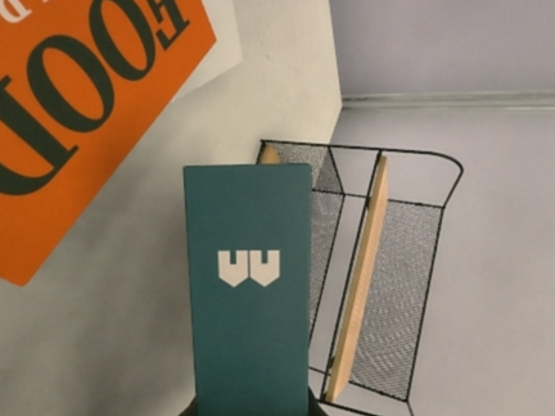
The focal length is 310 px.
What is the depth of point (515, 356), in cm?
48.6
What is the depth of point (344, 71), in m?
0.749
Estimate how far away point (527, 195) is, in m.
0.588
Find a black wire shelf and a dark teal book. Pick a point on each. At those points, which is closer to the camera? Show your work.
Black wire shelf: pixel (368, 240), depth ≈ 35.2 cm
Dark teal book: pixel (264, 303), depth ≈ 10.2 cm
Compare the depths: 10.2 < 35.2
Closer: dark teal book
